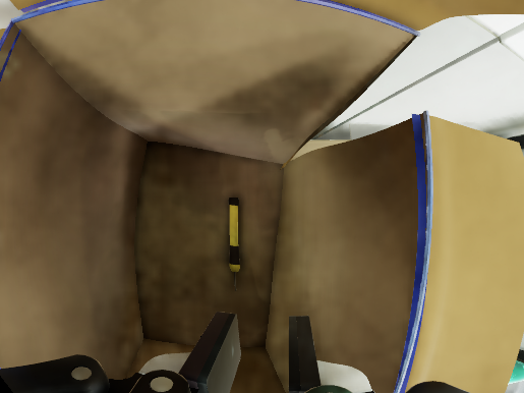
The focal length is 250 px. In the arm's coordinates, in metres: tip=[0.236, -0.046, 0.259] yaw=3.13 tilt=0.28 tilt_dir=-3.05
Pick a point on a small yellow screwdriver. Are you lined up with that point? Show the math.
Small yellow screwdriver: at (234, 237)
Going straight down, the gripper lands at: (232, 241)
Gap right in the image: about 0.002 m
Gap up in the image: about 0.005 m
Image right, in the arm's axes = (cos(yaw), sin(yaw)) = (cos(3.13), sin(3.13)) = (-1.000, 0.012)
Image up, in the arm's axes = (-sin(yaw), cos(yaw)) = (-0.012, -1.000)
Move = gap right * image right + gap up * image up = 0.002 * (-1.000, 0.012) + 0.005 * (-0.012, -1.000) = (-0.002, -0.005) m
Target = tip + move = (0.236, -0.046) + (-0.002, -0.005) = (0.234, -0.051) m
Distance to move = sqrt((-0.002)^2 + (-0.005)^2) = 0.005 m
Lined up (within 0.02 m)? 0.005 < 0.02, so yes
